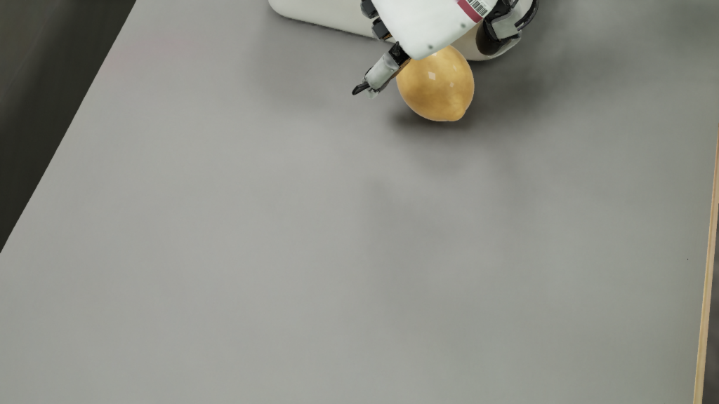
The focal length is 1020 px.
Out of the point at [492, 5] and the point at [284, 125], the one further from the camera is the point at [284, 125].
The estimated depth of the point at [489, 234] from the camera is 862 mm.
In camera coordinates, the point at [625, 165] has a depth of 889 mm.
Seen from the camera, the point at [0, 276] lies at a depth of 889 mm.
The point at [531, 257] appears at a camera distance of 844 mm.
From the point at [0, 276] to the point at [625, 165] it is 554 mm.
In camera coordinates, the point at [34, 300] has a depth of 870 mm.
